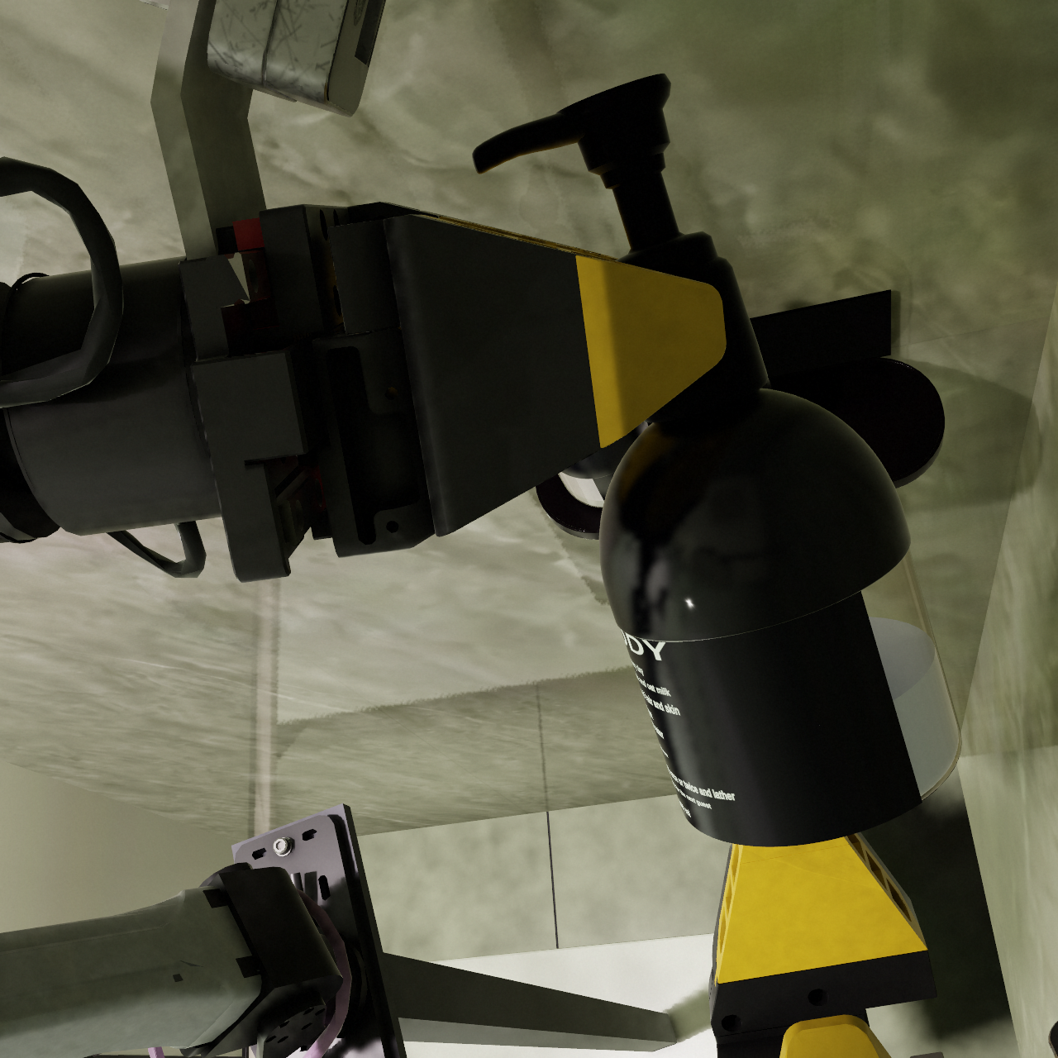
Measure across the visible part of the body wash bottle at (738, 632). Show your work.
Actual span ~ 6.3 cm
Endpoints: (633, 666), (917, 576)
Span in pixels = sqrt((917 - 633)**2 + (666 - 576)**2) = 298 px
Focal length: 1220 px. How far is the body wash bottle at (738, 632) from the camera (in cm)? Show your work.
Distance = focal length * actual span / span in pixels = 1220 * 6.3 / 298 = 25.8 cm
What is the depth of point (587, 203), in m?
0.648
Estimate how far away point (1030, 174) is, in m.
0.653
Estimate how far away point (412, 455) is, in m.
0.235
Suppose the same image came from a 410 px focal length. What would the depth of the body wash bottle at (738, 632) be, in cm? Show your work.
Distance = focal length * actual span / span in pixels = 410 * 6.3 / 298 = 8.7 cm
